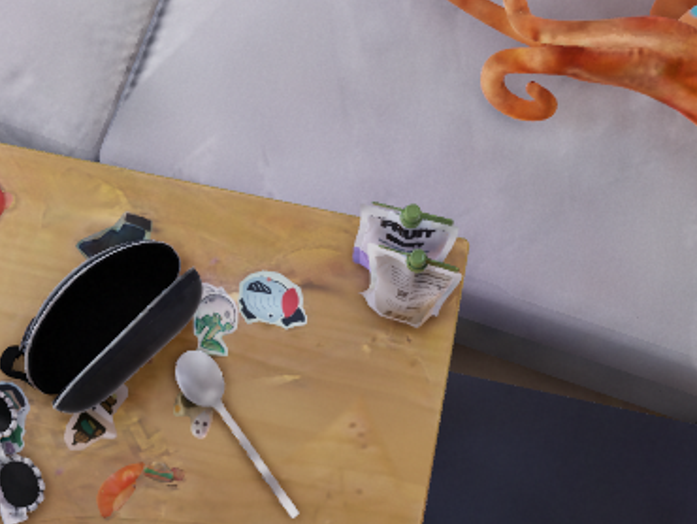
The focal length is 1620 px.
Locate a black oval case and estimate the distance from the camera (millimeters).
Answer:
(104,294), 1373 millimeters

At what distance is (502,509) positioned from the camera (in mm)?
1888

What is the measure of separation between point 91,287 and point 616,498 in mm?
790

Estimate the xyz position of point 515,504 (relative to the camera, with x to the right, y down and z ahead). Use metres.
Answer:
(0.191, 0.278, 1.891)

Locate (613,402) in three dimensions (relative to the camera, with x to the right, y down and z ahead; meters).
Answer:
(0.379, 0.201, 2.358)

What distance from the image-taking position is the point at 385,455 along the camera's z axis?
1.352 meters

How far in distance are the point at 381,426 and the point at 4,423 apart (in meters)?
0.309

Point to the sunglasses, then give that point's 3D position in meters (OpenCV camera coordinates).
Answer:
(14, 474), at (-0.269, 0.170, 1.305)

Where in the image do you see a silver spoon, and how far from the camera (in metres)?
(208, 389), 1.355 metres

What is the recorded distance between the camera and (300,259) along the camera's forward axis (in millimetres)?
1398

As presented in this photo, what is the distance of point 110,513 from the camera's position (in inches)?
51.91

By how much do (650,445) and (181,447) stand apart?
76.7 cm

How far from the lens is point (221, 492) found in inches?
52.41

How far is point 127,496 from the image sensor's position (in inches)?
52.12

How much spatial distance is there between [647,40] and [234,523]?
826 mm

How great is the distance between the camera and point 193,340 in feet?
4.489

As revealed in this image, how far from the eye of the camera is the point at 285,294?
1387mm
